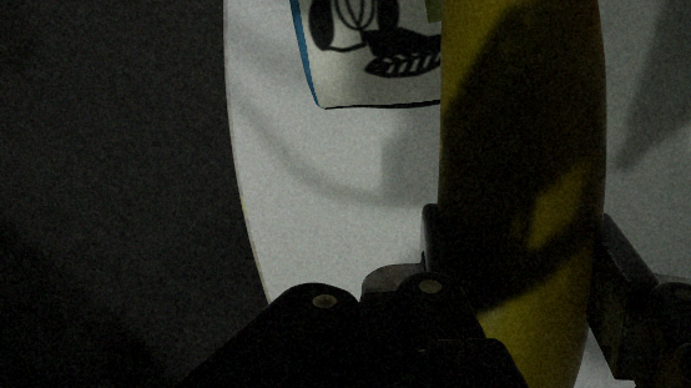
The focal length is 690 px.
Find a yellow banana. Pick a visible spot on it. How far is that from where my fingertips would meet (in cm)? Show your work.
Where the fingertips would meet: at (511, 240), depth ≈ 16.9 cm
Yellow banana: at (492, 43), depth ≈ 14.3 cm
Ahead = object depth - fingertip depth = 14.3 - 16.9 = -2.6 cm
Right of the fingertips ≈ -0.8 cm
Down from the fingertips ≈ -4.6 cm
Straight-line distance = √(ahead² + right² + down²) = √((-2.6)² + (-0.8)² + (-4.6)²) = 5.3 cm
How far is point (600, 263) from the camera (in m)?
0.149
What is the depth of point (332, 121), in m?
0.336
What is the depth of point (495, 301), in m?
0.149
